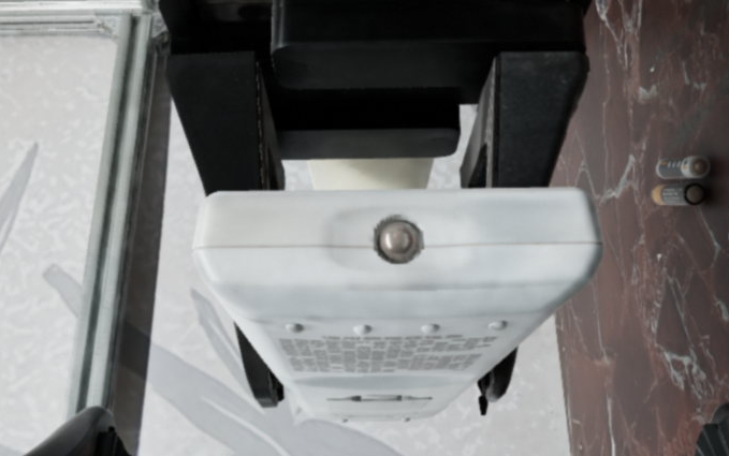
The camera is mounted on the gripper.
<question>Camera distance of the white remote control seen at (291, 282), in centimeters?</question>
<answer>around 10.2 centimeters</answer>
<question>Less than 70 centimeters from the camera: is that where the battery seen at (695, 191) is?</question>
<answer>yep</answer>
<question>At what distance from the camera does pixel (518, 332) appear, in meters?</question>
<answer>around 0.120 meters</answer>
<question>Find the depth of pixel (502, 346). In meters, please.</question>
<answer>around 0.132 meters</answer>
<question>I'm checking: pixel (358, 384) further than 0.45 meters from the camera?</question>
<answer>nope</answer>
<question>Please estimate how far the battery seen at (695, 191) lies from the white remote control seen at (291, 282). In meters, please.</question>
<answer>around 0.346 meters</answer>
